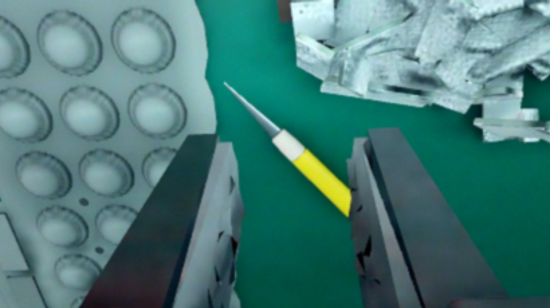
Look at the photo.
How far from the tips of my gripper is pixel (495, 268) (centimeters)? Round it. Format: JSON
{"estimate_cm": 16}
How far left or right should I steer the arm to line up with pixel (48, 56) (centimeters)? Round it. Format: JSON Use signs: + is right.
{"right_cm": -8}
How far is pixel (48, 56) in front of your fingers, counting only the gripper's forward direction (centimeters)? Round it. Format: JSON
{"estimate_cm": 9}
